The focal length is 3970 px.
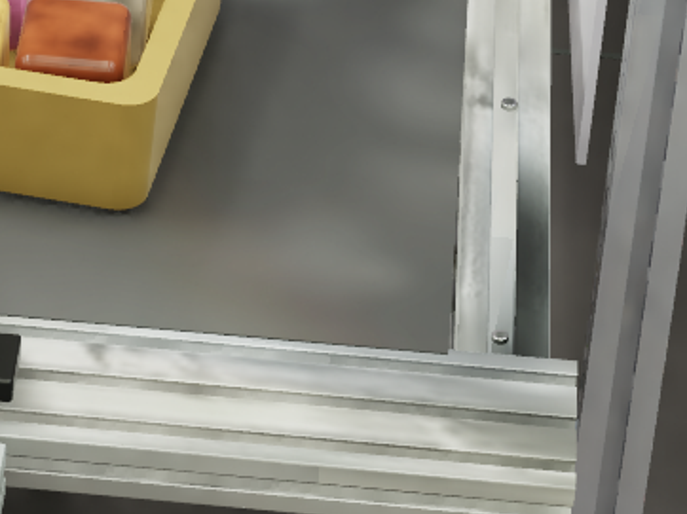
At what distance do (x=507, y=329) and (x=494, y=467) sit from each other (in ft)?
0.383

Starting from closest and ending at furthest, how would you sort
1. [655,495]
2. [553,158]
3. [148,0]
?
1. [148,0]
2. [655,495]
3. [553,158]

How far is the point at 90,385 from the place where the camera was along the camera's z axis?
1.775 meters

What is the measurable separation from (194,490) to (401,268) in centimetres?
16.8

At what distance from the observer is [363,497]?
1.760 metres

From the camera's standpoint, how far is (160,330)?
180.9 cm

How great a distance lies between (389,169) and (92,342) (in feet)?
0.627

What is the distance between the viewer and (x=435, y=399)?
5.851 ft

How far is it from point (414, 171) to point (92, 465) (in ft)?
0.826

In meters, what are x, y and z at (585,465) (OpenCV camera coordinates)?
(0.128, 0.111, 2.109)

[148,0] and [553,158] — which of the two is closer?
[148,0]

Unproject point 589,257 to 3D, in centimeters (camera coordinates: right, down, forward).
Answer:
(19.4, 0.0, 314.3)

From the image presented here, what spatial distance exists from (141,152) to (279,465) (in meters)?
0.190

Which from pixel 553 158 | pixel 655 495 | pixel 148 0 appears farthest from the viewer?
pixel 553 158

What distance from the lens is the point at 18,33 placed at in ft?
6.403

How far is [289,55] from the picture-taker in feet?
6.520

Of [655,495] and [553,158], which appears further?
[553,158]

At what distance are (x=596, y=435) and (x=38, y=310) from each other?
15.71 inches

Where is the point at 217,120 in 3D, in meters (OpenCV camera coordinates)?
(-0.062, -0.067, 1.940)

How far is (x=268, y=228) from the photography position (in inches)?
73.75

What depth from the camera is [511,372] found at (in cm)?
181.0

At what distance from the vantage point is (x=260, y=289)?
1836 mm
